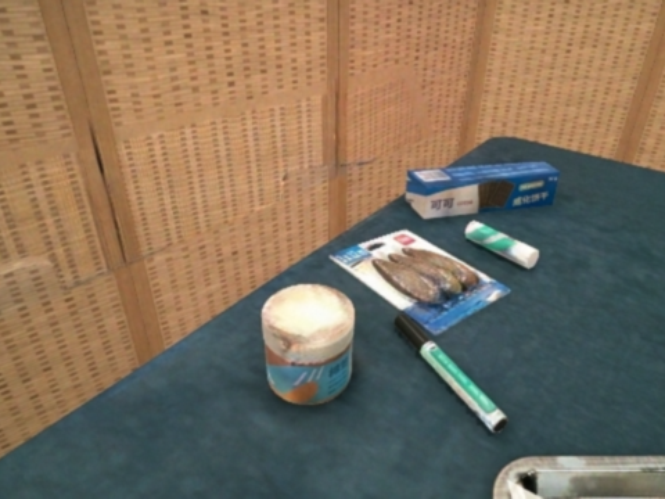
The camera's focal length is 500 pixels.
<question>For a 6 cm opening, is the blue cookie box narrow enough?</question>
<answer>No</answer>
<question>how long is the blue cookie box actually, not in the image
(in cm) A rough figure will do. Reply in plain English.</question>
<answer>I'd put the blue cookie box at 22 cm.</answer>
